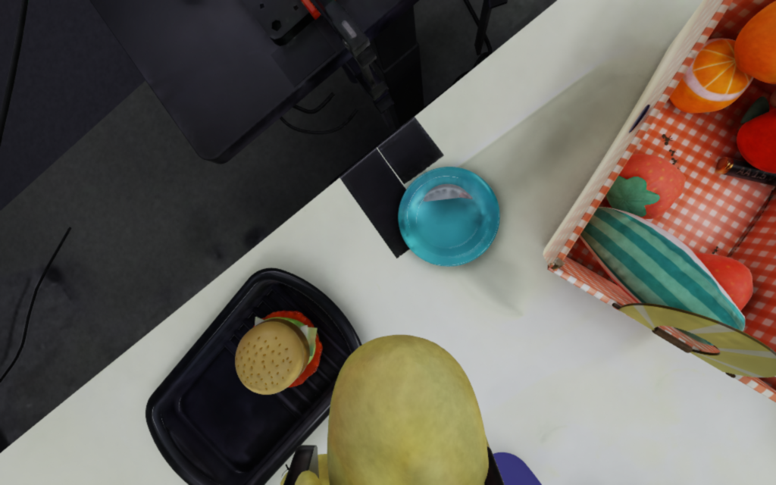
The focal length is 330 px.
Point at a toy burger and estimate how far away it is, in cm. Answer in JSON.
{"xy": [297, 343], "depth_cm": 30.3}
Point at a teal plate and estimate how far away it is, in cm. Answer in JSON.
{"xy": [464, 218], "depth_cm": 32.7}
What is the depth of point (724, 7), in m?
0.207
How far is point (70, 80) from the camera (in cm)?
130.8
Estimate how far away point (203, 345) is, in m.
0.343
